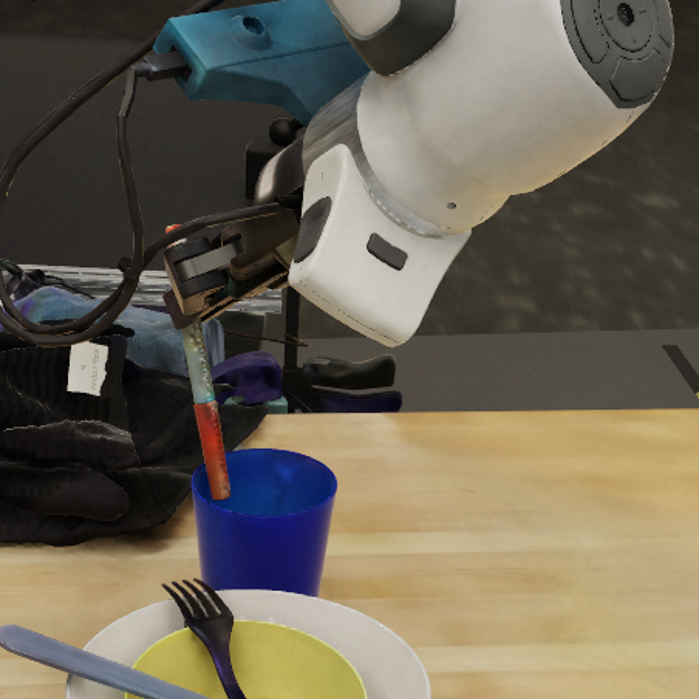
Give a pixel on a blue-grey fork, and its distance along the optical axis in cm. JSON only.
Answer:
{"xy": [13, 639], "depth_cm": 85.8}

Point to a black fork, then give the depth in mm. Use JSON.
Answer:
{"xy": [214, 642], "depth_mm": 914}

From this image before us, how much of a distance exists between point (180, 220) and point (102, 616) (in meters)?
0.83

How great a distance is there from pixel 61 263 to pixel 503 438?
23.21 inches

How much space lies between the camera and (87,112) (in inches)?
85.22

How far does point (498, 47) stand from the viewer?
0.75 metres

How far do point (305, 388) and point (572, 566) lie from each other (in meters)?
0.52

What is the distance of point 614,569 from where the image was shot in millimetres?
1142

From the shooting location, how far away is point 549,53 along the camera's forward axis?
2.428ft

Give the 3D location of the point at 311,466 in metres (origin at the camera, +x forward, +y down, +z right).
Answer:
(1.055, 0.068, -0.022)

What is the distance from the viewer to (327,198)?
32.63 inches

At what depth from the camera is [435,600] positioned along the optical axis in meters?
1.10

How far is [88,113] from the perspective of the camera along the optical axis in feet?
7.08

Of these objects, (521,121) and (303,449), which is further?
(303,449)

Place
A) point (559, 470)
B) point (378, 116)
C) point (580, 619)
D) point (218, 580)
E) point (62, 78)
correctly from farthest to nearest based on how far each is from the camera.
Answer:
1. point (62, 78)
2. point (559, 470)
3. point (580, 619)
4. point (218, 580)
5. point (378, 116)

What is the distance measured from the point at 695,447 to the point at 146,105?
108.2 centimetres

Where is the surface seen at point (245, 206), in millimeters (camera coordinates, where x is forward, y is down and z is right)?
(1891, -148, -108)

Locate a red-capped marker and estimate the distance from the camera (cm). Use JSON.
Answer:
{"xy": [207, 439], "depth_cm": 102.7}

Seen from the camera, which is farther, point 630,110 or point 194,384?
point 194,384

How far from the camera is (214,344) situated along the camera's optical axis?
142.3 centimetres
